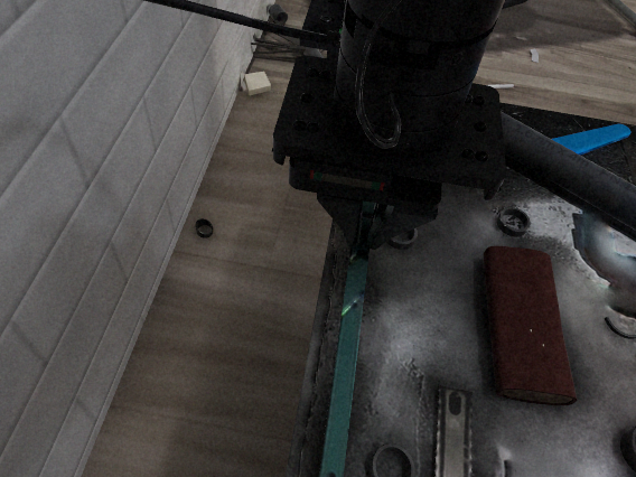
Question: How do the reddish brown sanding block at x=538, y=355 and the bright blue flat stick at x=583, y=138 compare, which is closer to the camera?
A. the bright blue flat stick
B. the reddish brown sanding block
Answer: B. the reddish brown sanding block

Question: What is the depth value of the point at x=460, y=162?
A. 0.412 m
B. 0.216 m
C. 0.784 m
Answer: B. 0.216 m

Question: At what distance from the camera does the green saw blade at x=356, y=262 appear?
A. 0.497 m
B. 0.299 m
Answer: B. 0.299 m

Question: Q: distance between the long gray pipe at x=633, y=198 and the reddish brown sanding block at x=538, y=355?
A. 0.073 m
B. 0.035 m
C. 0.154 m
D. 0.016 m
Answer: C. 0.154 m

